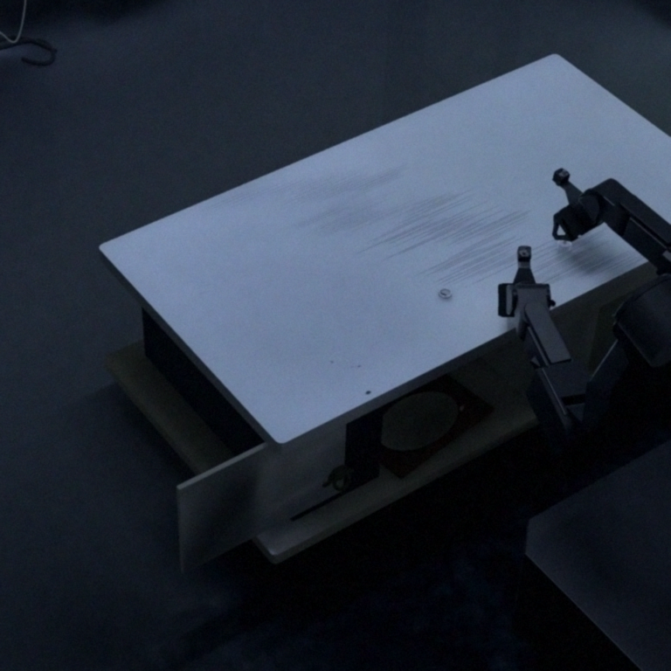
> Estimate the camera's range to the grey oval disc located at [422, 411]. I need it in feet.
Around 12.1 ft
> Which of the point at [643, 658] and the point at [439, 165] is at the front, depth-wise?
The point at [643, 658]
> i need the depth for the point at [355, 214]
I need it in feet.
Around 12.1 ft
